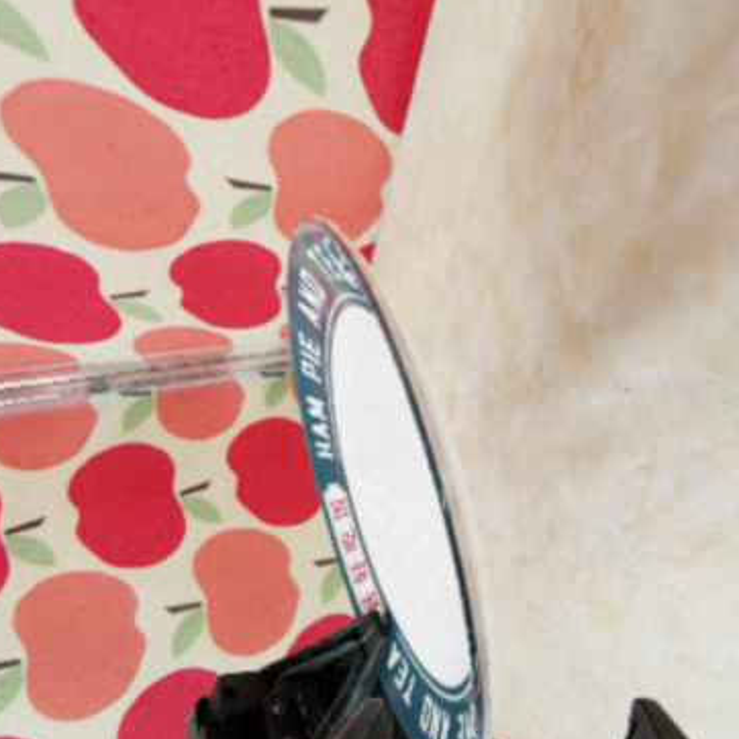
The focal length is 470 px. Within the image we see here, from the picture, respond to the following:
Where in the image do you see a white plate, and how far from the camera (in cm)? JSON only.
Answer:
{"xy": [362, 350], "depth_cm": 16.6}

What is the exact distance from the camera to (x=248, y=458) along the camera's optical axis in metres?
0.80

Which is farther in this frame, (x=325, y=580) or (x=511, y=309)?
(x=325, y=580)

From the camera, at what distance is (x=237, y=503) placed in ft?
2.51

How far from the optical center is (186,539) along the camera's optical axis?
729 millimetres

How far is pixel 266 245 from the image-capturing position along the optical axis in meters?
0.68

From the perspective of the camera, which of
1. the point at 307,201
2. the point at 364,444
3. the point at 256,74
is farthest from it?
the point at 307,201

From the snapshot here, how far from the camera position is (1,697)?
0.62 m

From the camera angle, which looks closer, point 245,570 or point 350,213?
point 350,213

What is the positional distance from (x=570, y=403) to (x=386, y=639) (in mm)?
213

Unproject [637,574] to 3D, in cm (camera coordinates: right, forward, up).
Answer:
(18.1, 26.3, -13.8)

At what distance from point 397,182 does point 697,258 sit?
1.346 feet

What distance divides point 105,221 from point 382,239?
0.951 ft

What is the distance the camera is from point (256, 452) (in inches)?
31.88

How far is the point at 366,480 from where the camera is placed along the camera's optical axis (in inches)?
7.91

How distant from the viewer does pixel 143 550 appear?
2.349 feet

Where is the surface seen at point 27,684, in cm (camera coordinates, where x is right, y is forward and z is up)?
(-41.1, 62.4, -40.3)

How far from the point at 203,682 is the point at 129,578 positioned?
0.578 ft
